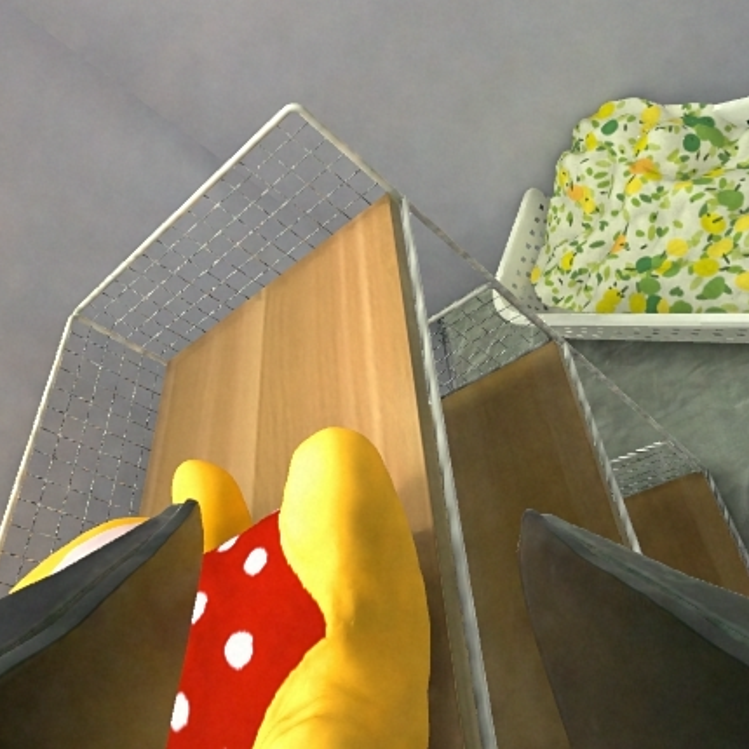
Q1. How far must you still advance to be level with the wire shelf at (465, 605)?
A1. 0.033 m

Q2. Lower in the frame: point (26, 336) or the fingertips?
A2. the fingertips

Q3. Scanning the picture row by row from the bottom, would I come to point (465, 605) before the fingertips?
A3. yes

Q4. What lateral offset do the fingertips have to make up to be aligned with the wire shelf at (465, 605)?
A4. right: 0.037 m

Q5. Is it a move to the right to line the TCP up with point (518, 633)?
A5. yes

